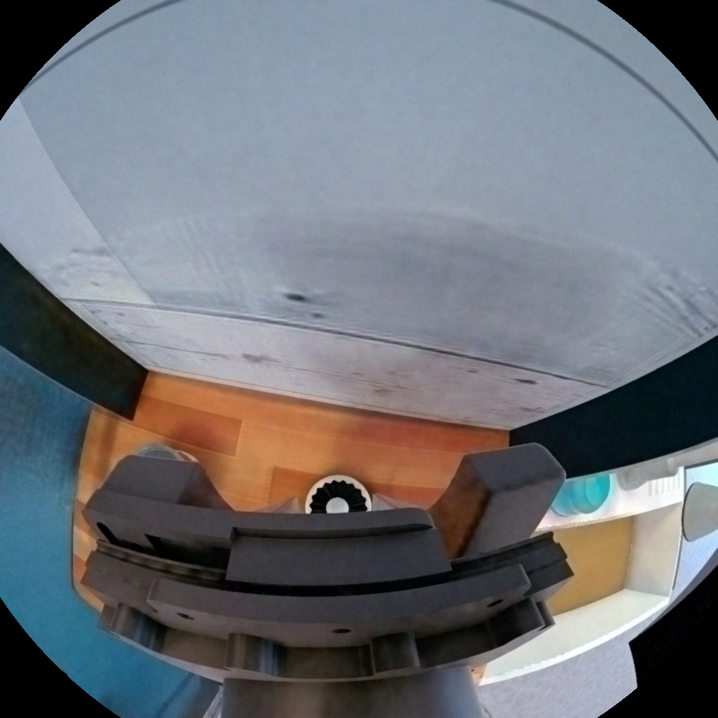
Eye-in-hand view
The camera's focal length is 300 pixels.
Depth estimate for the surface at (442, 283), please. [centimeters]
About 7.7 centimeters from the camera.

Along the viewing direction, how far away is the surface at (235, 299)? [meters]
That's 0.100 meters.

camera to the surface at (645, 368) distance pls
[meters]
0.090 meters from the camera.

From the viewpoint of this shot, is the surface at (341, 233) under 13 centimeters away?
Yes.

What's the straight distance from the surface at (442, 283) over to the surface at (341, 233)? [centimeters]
They're about 3.0 centimeters apart.

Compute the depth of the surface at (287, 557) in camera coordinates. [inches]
Maybe 1.3 inches.

